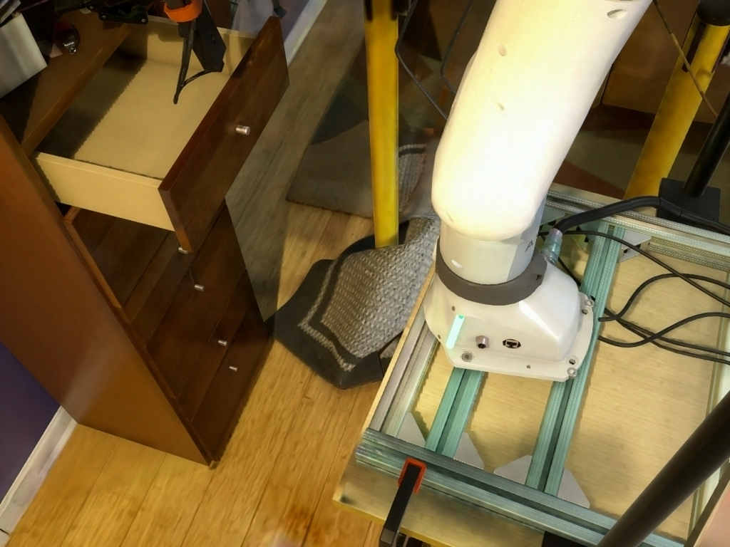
Looking from the camera, how much further away is the spot at (621, 402) than the spot at (716, 466)?
[A] 0.5 m
[B] 0.2 m
[C] 2.3 m
[D] 1.1 m
[A] 0.5 m
Is the distance from the camera to the spot at (157, 271) greater than the distance to the spot at (319, 320)?
[A] No
[B] Yes
[A] No
camera to the drawer located at (235, 363) distance pls
[A] 7.0 m
[B] 3.5 m
[C] 1.7 m
[C] 1.7 m
Tell me: the spot at (72, 317) or the spot at (213, 174), which is nearer the camera?
[A] the spot at (72, 317)
[B] the spot at (213, 174)
[B] the spot at (213, 174)
How far off is the spot at (52, 498) from whoever took this picture?
[A] 1.7 m
[B] 3.0 m
[A] 1.7 m
